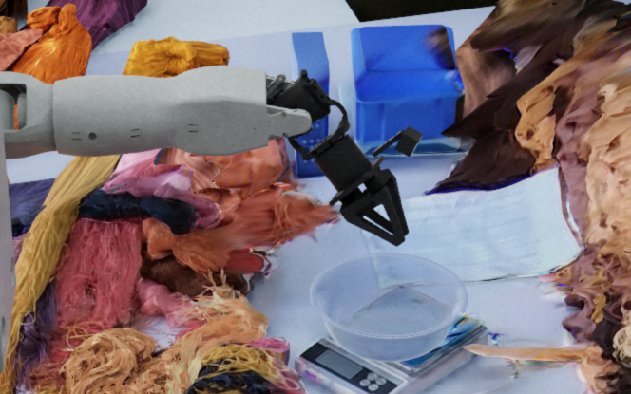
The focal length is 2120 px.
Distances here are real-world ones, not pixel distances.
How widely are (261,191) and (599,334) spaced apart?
0.588 meters

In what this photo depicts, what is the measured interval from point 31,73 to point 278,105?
0.744 m

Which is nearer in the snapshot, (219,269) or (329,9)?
(219,269)

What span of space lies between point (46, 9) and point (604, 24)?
91.0cm

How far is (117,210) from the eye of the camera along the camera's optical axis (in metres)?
2.853

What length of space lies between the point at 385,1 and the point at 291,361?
3.550ft

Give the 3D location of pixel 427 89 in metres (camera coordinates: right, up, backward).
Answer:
(0.168, 0.161, -3.192)

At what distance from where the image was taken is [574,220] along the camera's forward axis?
9.866ft

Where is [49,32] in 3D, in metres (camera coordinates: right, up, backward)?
(-0.434, 0.269, -3.467)

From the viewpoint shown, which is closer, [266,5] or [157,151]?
[157,151]

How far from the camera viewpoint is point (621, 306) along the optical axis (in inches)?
108.37

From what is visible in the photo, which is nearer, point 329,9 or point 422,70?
point 422,70

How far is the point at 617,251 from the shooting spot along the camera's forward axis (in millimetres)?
2869

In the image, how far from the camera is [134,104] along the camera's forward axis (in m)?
2.721

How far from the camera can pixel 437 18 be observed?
144.30 inches

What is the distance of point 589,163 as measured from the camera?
3.064 m

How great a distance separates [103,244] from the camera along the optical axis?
2.838m

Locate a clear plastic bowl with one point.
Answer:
(399, 328)
